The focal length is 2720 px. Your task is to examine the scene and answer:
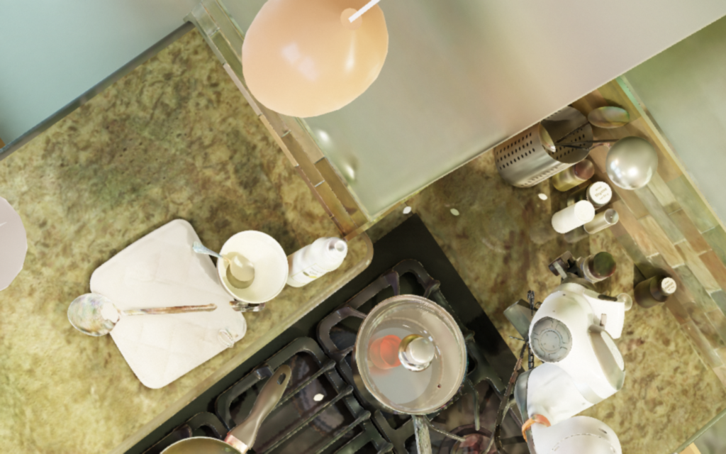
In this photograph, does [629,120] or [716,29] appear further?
[629,120]

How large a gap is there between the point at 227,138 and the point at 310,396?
455 mm

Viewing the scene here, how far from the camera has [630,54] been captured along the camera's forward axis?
132.66 inches

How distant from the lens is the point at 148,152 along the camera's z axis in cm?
420.9

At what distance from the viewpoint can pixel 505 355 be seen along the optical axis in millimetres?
4549

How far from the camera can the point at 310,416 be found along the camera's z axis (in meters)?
4.40

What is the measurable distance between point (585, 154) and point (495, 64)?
883 millimetres

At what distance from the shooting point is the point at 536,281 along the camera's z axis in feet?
15.10

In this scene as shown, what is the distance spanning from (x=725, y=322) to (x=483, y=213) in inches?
17.57

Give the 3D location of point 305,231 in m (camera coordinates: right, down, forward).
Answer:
(-0.091, 0.007, 4.278)

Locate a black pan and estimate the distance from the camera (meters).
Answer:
(242, 431), 4.245 meters

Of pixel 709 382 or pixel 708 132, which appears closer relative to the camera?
pixel 708 132

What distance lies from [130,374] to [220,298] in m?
0.19

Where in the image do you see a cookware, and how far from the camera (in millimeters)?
(407,347), 4288 millimeters

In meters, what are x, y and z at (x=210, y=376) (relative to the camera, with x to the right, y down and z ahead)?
(-0.235, 0.229, 4.172)

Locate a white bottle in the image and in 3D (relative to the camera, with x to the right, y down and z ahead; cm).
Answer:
[301, 267], at (-9.4, 6.1, 416.0)

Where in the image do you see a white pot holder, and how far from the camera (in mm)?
(157, 348), 4138 mm

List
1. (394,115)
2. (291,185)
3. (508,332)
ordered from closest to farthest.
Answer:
(394,115) → (291,185) → (508,332)

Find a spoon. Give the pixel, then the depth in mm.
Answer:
(238,269), 4209 mm

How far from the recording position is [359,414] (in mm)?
4394

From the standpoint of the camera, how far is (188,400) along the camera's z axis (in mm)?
4156

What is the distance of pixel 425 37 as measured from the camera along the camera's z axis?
3.75 m

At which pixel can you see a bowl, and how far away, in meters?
(270, 261), 4.213 meters
